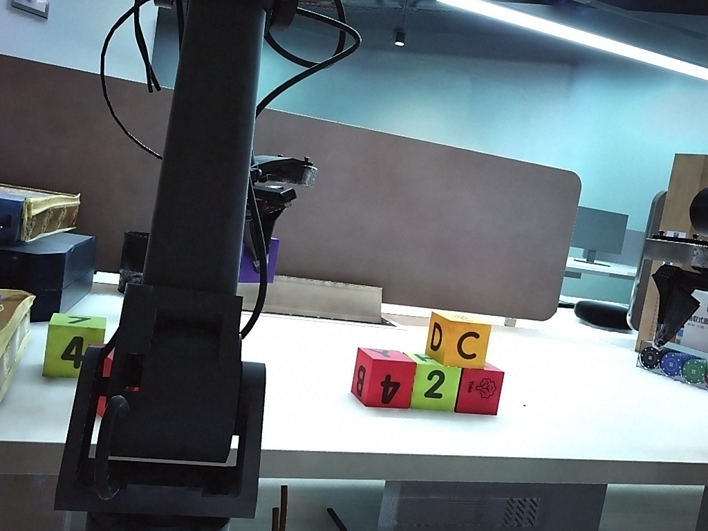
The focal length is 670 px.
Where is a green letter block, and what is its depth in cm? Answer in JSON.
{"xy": [433, 390], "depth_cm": 71.0}
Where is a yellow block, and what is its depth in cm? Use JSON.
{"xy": [453, 350], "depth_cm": 71.1}
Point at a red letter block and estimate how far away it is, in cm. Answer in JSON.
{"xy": [390, 368], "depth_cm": 69.1}
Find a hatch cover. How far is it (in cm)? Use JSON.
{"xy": [360, 303], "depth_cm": 124.7}
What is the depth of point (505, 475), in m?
0.612
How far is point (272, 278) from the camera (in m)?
0.751
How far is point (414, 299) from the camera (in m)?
1.329
